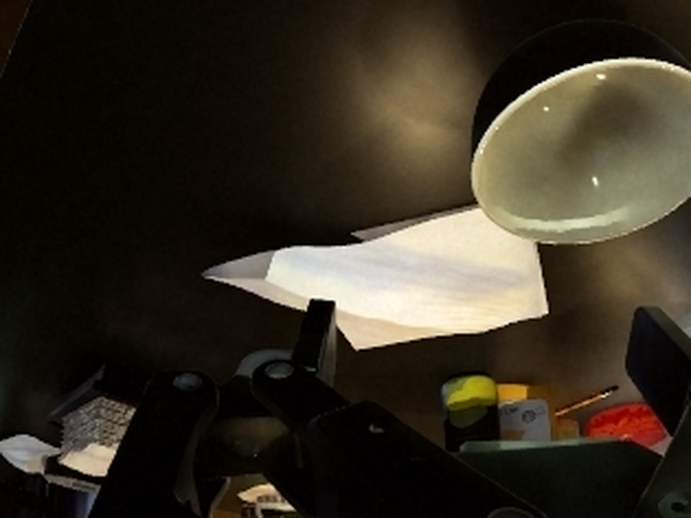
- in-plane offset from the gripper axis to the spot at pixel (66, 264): 0.279 meters left and 0.070 meters down.
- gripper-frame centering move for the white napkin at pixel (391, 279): 0.029 meters left and 0.073 meters down.
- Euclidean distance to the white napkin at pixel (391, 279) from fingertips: 0.220 meters.
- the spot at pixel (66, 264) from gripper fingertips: 0.359 meters.
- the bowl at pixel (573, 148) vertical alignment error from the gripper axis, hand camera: 0.030 meters up.
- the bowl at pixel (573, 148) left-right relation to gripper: Right.
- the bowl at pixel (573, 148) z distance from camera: 0.285 meters.
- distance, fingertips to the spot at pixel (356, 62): 0.143 meters.
